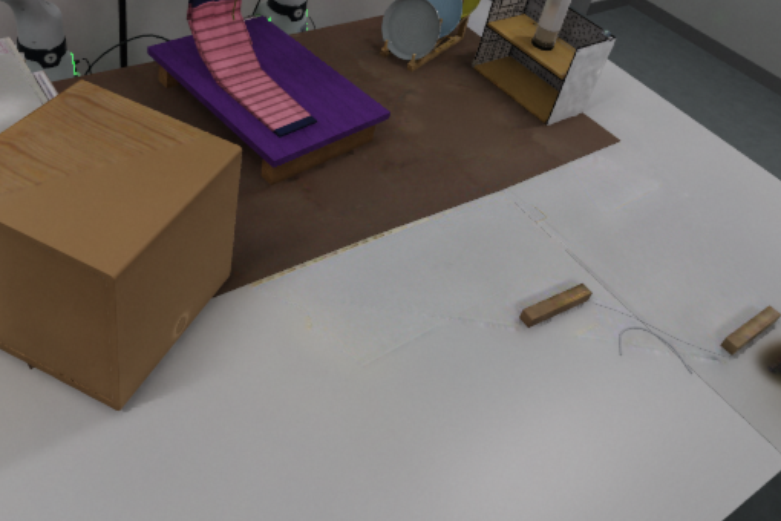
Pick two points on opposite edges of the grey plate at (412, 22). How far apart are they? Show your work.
Physical size ≈ 18.2 cm
Edges: (381, 27), (441, 27)
Size in the image = 441 - 381 = 60 px
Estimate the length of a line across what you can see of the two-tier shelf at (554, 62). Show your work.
Physical size ≈ 35.7 cm
Edges: (487, 20), (594, 88)
Size in the image = sqrt((594 - 487)^2 + (88 - 20)^2) = 127 px
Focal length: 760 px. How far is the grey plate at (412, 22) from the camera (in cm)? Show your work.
Depth = focal length * physical size / size in the image = 760 * 18.2 / 60 = 230.5 cm
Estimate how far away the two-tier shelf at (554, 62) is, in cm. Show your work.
Depth = focal length * physical size / size in the image = 760 * 35.7 / 127 = 213.6 cm
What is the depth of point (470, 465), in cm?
127.3
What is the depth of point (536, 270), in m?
1.659
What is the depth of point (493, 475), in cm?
126.5
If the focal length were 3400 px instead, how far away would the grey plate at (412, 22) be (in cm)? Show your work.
Depth = focal length * physical size / size in the image = 3400 * 18.2 / 60 = 1031.3 cm
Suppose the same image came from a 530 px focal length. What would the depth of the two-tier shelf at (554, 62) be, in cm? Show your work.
Depth = focal length * physical size / size in the image = 530 * 35.7 / 127 = 149.0 cm
